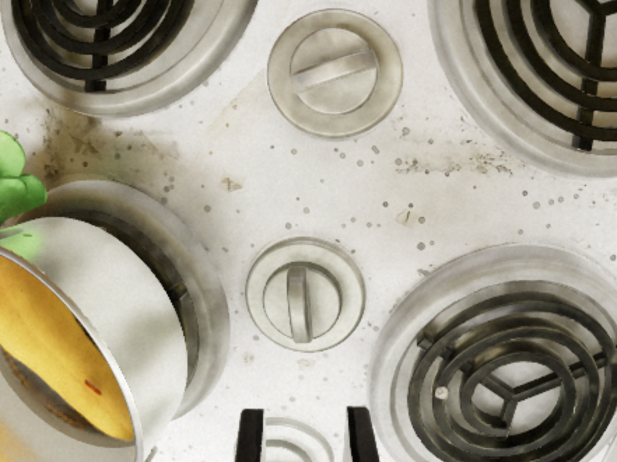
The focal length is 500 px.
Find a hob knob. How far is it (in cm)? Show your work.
Location: (305, 298)
Opposite edges: (273, 271), (330, 328)
Size in the image = sqrt((330 - 273)^2 + (328 - 271)^2) = 81 px
Physical size: about 3.4 cm
Distance from the camera = focal length * physical size / size in the image = 500 * 3.4 / 81 = 21.0 cm
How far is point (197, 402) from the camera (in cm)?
23.9
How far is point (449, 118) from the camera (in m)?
0.187
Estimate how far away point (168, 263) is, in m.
0.223
